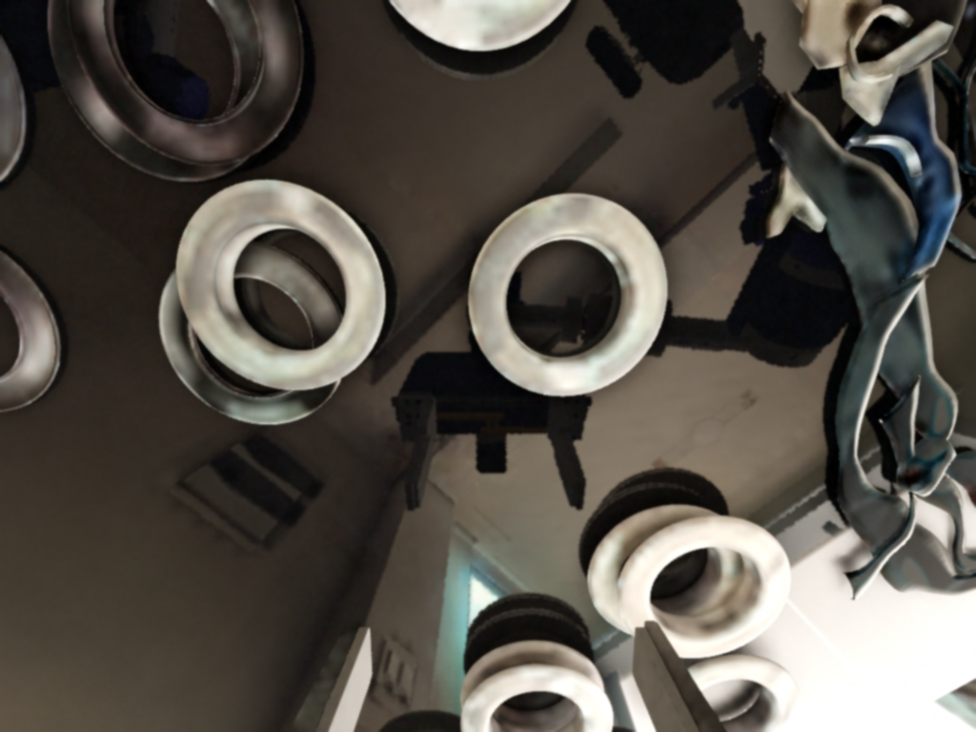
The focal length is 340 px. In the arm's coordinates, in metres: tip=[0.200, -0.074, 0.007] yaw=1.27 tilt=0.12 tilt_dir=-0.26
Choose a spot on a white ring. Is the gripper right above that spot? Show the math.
White ring: at (633, 600)
Going straight down, the gripper lands at: (497, 552)
Error right in the image ≈ 0.051 m
Error up in the image ≈ -0.005 m
Image right, in the arm's axes = (cos(yaw), sin(yaw)) = (cos(1.27), sin(1.27)) = (0.296, 0.955)
Image up, in the arm's axes = (-sin(yaw), cos(yaw)) = (-0.955, 0.296)
Move = error right · image right + error up · image up = 0.051 · (0.296, 0.955) + (-0.005) · (-0.955, 0.296) = (0.020, 0.047) m
Goal = tip + move = (0.200, -0.074) + (0.020, 0.047) = (0.220, -0.027) m
Distance to move = √(0.020² + 0.047²) = 0.051 m
Lined up (within 0.02 m)? 0.051 ≥ 0.02, so no
